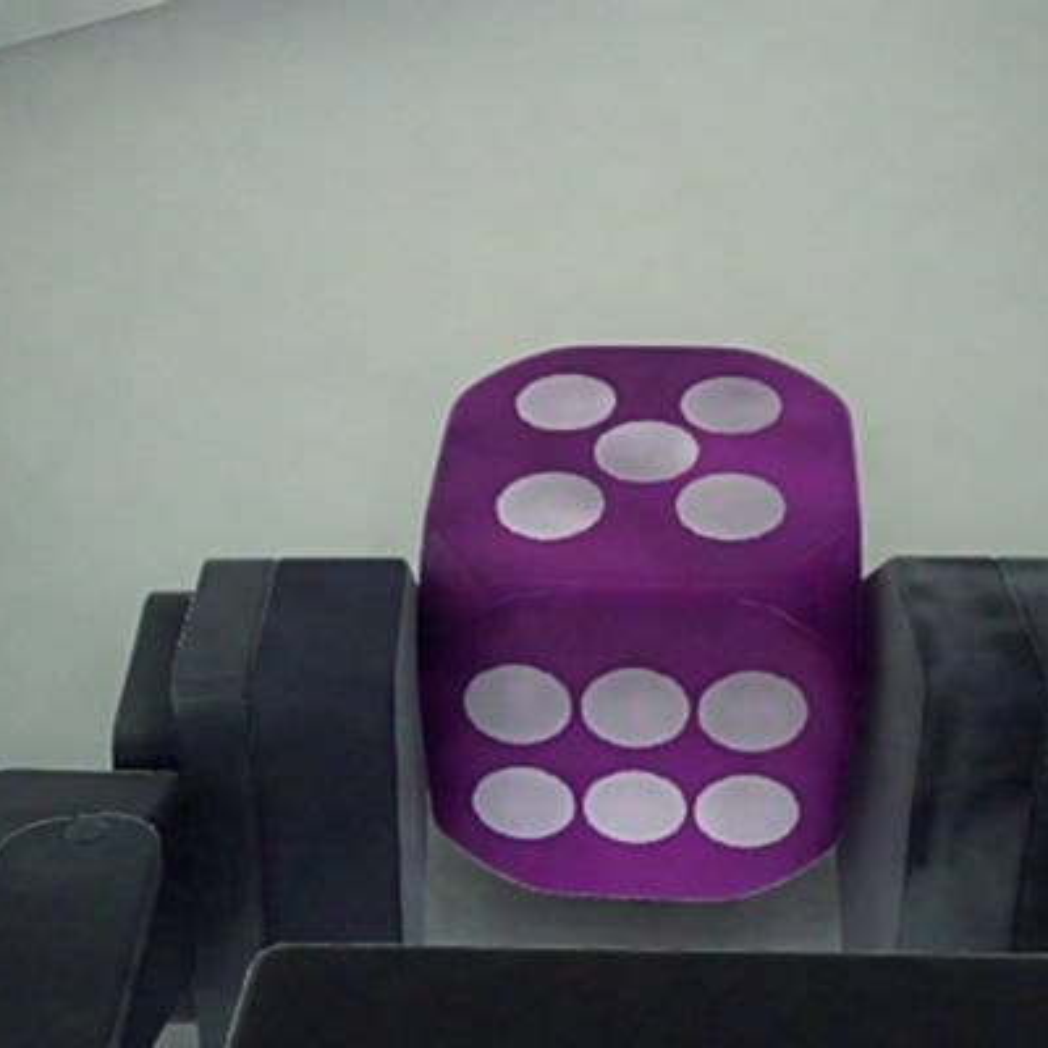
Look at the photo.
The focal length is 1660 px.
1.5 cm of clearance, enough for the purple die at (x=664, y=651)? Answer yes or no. no
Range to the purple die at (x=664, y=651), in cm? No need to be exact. approximately 13 cm
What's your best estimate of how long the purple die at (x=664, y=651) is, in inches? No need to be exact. approximately 2 in
